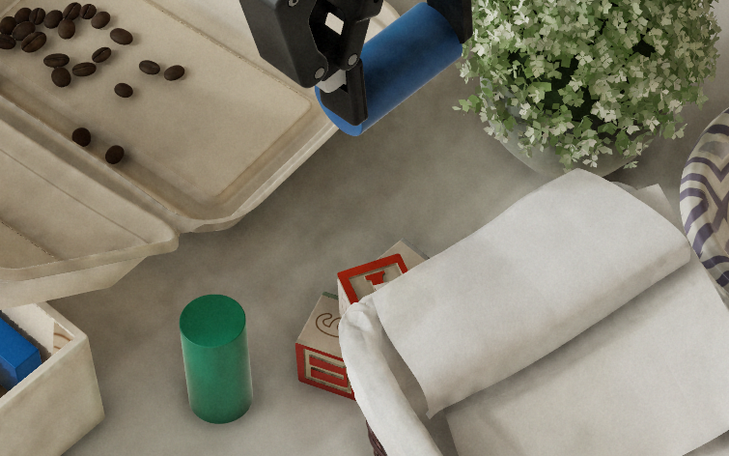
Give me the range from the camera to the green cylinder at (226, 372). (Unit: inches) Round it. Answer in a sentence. The distance from the camera to the green cylinder at (226, 372) is 44 in.
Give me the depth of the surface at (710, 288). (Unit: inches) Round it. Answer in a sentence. The estimated depth of the surface at (710, 288) from the camera is 42 in.
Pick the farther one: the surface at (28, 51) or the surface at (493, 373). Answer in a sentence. Of the surface at (28, 51) and the surface at (493, 373), the more remote from the camera is the surface at (28, 51).
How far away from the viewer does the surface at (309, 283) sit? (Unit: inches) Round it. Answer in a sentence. The range from the camera to the surface at (309, 283) is 47 in.
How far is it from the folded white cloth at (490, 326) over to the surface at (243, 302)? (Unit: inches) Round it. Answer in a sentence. The straight-line distance between the folded white cloth at (490, 326) and the surface at (243, 302) is 7 in.
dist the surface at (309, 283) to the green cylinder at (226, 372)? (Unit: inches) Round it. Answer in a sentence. Measured in 3D, the distance from the surface at (309, 283) to the green cylinder at (226, 372) is 4 in.
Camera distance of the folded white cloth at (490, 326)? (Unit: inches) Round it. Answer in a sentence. The distance from the camera to the folded white cloth at (490, 326) is 41 in.
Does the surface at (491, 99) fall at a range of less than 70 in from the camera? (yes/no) Yes
